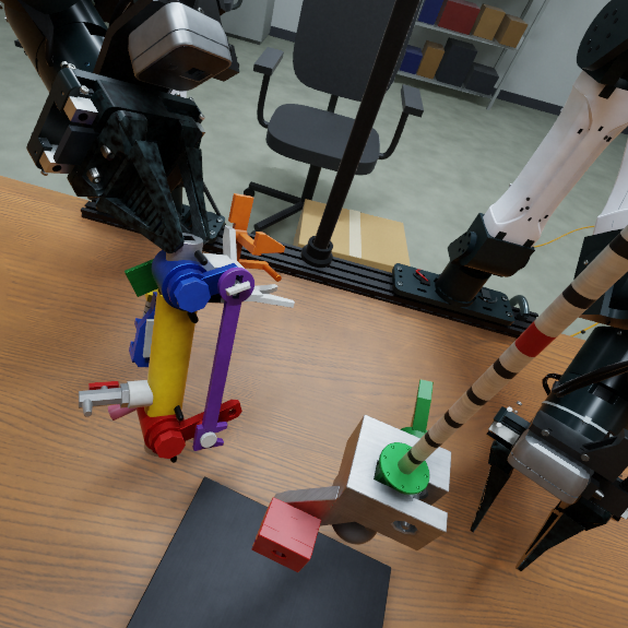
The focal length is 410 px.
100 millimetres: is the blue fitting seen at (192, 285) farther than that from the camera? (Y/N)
Y
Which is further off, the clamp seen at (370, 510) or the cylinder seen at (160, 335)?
cylinder
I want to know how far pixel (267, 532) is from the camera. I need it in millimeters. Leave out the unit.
181
